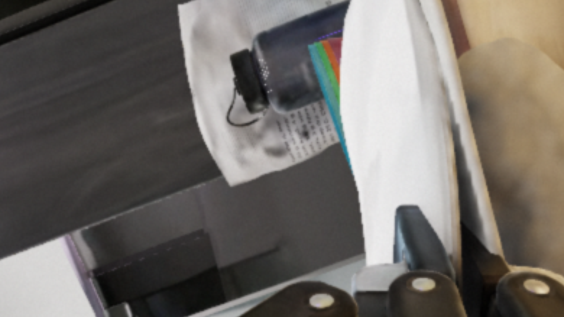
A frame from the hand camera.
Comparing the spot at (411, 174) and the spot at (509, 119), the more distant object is the spot at (509, 119).
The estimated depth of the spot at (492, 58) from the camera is 27.7 centimeters.
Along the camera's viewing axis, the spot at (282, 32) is 72.7 centimeters out.
